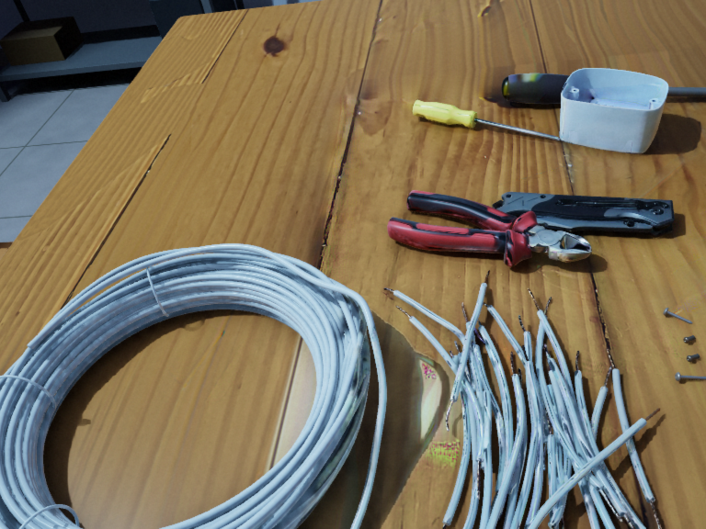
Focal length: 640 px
The distance of the diagonal cutters at <526, 239> from the folding knife at <577, 219> is about 0.052 meters.
The distance of the white socket housing box at <605, 95> from pixel <6, 323> is about 0.561 meters.
The distance of the cut wire at <620, 439> from pixel <558, 216> is about 0.201 meters.
The distance of pixel <242, 95> from pixel <384, 506> is about 0.547 meters.
The distance of pixel <488, 379> from pixel <551, 324> is about 0.063 meters.
The camera is separated from pixel <6, 323> by 0.518 meters.
